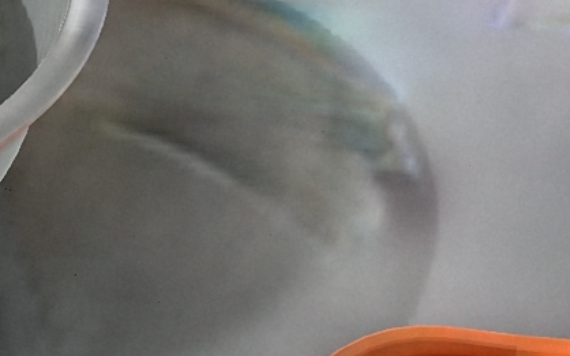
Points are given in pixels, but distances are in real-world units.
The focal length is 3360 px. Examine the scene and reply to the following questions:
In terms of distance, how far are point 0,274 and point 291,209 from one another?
0.106 metres

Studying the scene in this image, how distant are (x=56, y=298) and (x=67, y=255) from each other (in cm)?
2.0

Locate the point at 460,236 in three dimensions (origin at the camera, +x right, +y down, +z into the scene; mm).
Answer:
(62, 21, 1186)

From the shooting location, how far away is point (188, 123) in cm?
122.1

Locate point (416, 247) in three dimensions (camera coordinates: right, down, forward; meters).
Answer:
(0.046, 0.024, 1.183)

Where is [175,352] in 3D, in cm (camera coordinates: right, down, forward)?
(-3.8, 6.0, 114.9)

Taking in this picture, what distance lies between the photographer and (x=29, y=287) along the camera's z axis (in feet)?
3.832

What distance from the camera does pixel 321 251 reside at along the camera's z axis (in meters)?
1.181

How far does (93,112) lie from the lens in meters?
1.224

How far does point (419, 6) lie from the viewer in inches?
49.70

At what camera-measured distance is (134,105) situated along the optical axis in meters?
1.226

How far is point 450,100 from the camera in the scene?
123.0 cm

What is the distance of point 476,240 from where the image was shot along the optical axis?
46.66 inches

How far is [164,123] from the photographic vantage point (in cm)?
122.1
